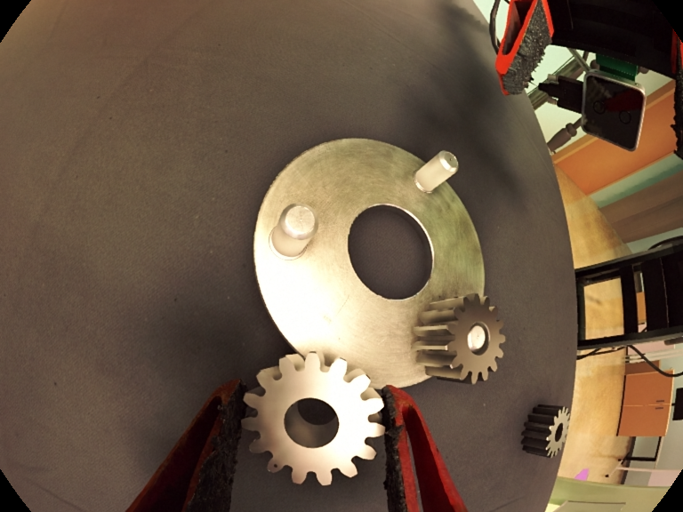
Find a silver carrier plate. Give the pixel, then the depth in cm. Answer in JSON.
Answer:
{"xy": [285, 260], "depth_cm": 11.7}

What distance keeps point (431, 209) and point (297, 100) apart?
10.7 centimetres

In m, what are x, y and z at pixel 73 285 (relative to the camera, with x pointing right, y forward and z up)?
(-0.123, 0.085, -0.014)

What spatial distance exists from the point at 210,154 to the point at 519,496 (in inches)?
13.35

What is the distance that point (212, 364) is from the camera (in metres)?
0.102

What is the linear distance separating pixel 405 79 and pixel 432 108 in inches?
1.38

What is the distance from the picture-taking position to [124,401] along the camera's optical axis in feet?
0.269

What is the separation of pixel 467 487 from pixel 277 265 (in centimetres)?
18.7

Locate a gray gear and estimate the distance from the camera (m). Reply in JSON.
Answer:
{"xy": [541, 436], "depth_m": 0.134}

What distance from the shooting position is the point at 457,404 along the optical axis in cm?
13.8

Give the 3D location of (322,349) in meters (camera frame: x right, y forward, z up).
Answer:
(-0.008, 0.113, -0.040)

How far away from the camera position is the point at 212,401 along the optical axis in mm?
67

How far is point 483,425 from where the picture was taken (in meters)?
0.141

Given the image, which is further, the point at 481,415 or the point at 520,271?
the point at 520,271

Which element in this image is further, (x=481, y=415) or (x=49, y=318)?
(x=481, y=415)

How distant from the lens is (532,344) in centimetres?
17.5

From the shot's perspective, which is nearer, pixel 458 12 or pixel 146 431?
pixel 146 431

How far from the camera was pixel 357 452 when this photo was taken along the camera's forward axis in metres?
0.064

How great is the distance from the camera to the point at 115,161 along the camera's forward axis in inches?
4.12
